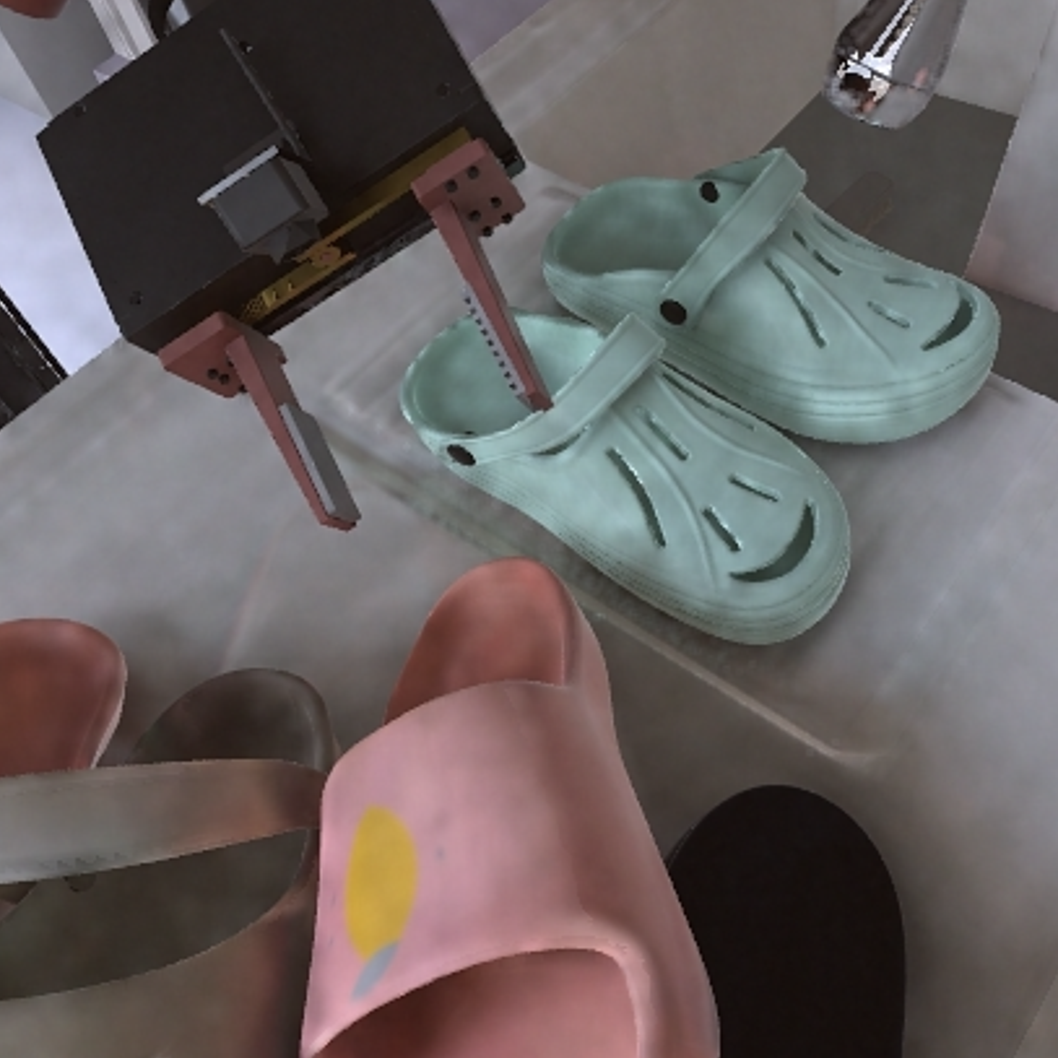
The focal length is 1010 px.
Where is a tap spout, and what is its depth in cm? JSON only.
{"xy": [895, 45], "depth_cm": 34.5}
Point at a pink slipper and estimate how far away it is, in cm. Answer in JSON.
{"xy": [510, 885], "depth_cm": 23.4}
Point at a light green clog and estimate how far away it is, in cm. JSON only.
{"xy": [669, 536], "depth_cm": 42.4}
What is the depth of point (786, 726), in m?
0.411
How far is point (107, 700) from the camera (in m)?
0.401
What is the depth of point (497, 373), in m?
0.518
